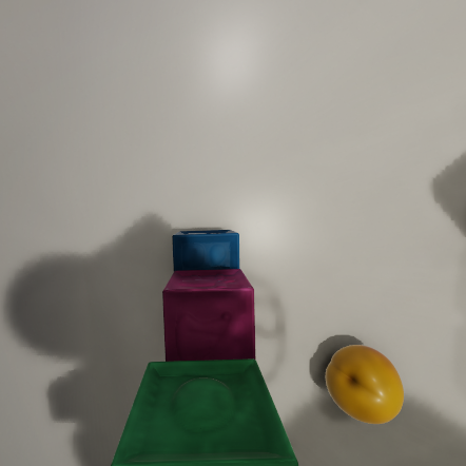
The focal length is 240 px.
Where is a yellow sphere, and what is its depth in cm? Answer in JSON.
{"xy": [353, 381], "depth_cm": 21.1}
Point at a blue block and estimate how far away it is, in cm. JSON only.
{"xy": [210, 243], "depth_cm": 19.7}
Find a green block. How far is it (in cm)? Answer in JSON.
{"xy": [222, 419], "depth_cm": 8.9}
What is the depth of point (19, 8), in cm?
23.6
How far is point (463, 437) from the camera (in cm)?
25.7
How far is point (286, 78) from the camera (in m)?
0.236
